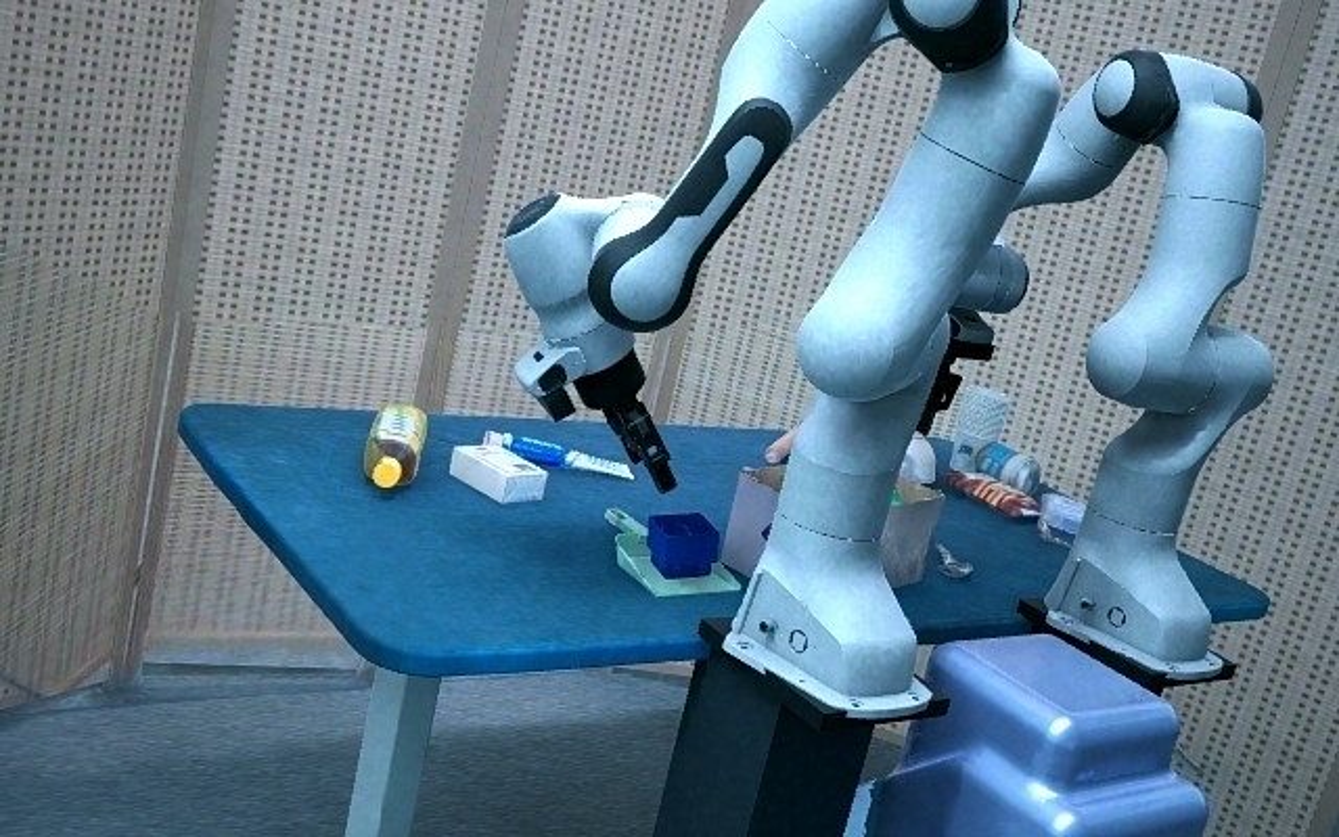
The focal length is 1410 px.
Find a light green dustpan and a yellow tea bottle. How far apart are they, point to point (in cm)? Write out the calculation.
Light green dustpan: at (632, 555), depth ≈ 163.6 cm
Yellow tea bottle: at (400, 432), depth ≈ 169.4 cm
Gap in the image plane ≈ 31.5 cm
Depth gap = 169.4 - 163.6 = 5.8 cm
Total distance = √(gap in the image plane² + depth gap²) = √(31.5² + 5.8²) = 32.0 cm
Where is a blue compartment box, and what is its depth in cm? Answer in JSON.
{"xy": [685, 545], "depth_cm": 158.2}
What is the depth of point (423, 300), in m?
2.624
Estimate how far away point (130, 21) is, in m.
2.131
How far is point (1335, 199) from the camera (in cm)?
243.6
